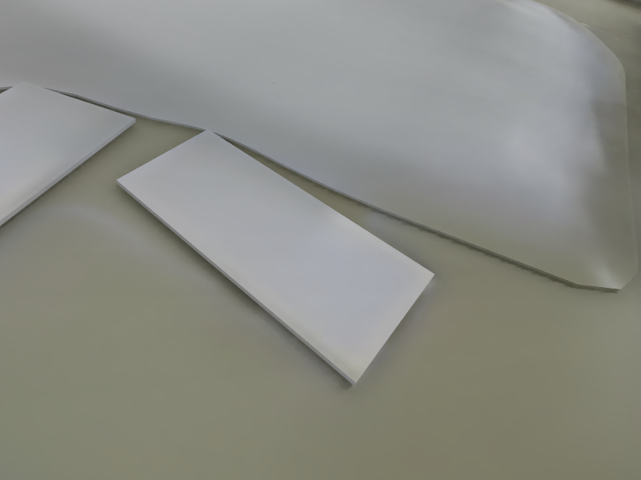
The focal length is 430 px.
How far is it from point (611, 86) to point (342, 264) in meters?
0.192

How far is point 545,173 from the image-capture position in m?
0.141

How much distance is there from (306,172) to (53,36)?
3.97 inches

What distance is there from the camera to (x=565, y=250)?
11.7cm

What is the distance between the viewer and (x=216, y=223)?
0.098m

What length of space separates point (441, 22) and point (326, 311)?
0.183m

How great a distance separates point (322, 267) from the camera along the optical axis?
9.6 centimetres

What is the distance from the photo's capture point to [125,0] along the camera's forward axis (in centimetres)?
16.2

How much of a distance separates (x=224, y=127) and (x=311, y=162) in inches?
1.14

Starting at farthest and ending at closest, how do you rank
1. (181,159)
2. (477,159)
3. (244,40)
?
(244,40) > (477,159) > (181,159)

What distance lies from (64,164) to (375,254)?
7.8 centimetres

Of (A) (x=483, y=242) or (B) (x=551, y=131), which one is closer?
(A) (x=483, y=242)

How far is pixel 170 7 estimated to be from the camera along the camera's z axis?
165mm

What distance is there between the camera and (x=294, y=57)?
6.15 inches

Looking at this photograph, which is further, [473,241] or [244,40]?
[244,40]

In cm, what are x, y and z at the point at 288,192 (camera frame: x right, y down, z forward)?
(-0.8, -1.2, 11.1)

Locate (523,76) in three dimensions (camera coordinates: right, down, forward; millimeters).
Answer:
(86, -70, 189)

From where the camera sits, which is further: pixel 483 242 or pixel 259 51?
pixel 259 51

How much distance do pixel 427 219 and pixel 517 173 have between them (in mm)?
41

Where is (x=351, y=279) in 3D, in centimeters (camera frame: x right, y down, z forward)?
(0.7, 0.9, 9.5)

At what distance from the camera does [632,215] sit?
138mm

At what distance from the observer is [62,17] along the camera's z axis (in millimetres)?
147

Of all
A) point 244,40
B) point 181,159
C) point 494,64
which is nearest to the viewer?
point 181,159
